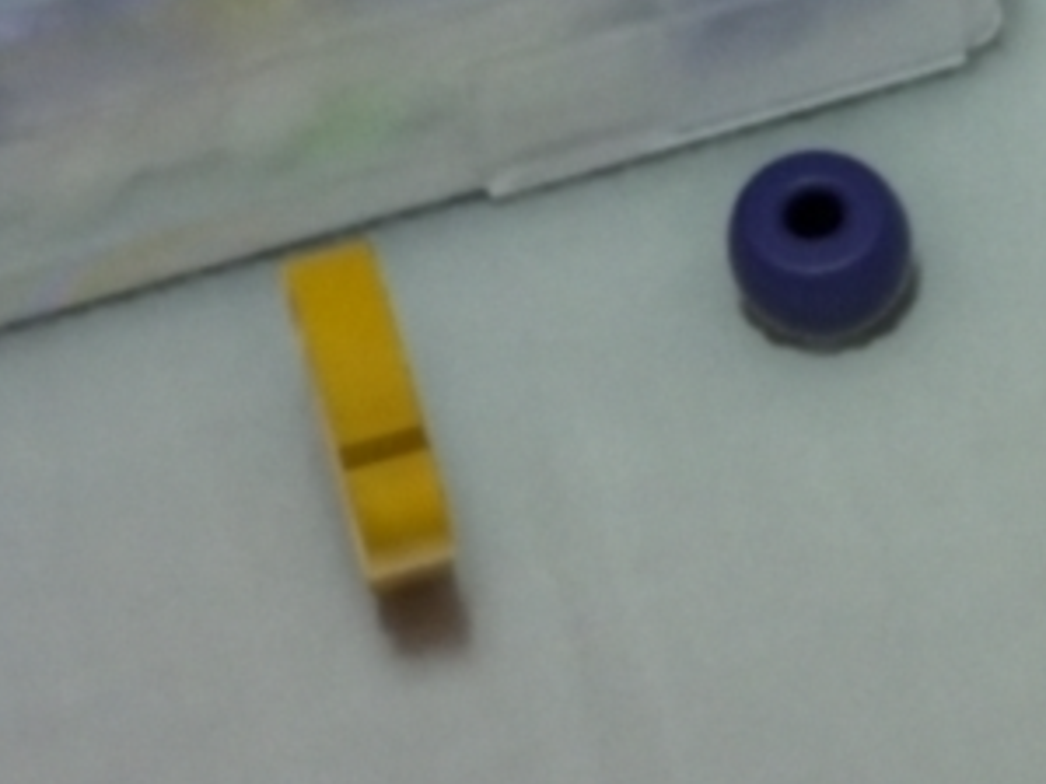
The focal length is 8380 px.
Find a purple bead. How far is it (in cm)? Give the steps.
Position in the image: (844, 271)
Opposite edges: (820, 151), (820, 339)
Size in the image = 339 - 151 = 188 px
Actual size ≈ 3.0 cm
Depth = focal length × actual size / size in the image = 8380 × 3.0 / 188 = 133.7 cm
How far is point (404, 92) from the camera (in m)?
1.343
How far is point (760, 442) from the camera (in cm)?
133.5
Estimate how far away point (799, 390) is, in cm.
134.0
